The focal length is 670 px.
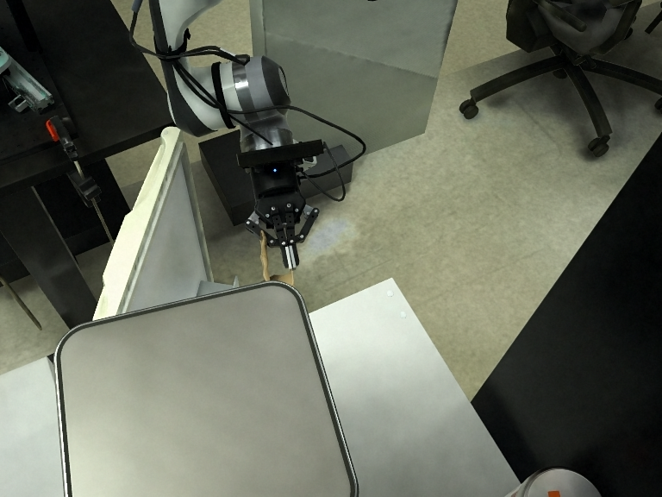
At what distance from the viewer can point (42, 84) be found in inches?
44.56

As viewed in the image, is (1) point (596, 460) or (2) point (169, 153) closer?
(1) point (596, 460)

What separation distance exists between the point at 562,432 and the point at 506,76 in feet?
5.538

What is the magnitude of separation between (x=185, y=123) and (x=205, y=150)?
3.410 ft

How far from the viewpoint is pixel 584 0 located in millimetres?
1863

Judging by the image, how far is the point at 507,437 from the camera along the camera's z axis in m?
0.869

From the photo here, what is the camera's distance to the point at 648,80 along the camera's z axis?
7.316 ft

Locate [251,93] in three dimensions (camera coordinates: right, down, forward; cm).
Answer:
(-11.9, -23.0, 99.4)

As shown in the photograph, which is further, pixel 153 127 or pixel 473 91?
pixel 473 91

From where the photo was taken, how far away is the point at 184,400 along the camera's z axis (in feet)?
1.635

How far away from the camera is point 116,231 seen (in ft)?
5.950

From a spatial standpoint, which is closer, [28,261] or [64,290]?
[28,261]

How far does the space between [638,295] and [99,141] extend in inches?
33.90

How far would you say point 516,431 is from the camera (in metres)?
0.837

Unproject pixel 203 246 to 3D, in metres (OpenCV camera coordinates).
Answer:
(-0.260, -0.004, 1.367)

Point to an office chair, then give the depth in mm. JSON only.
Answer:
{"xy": [529, 25], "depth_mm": 1885}

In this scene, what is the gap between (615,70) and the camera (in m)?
2.218

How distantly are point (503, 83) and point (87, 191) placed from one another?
1.528 m
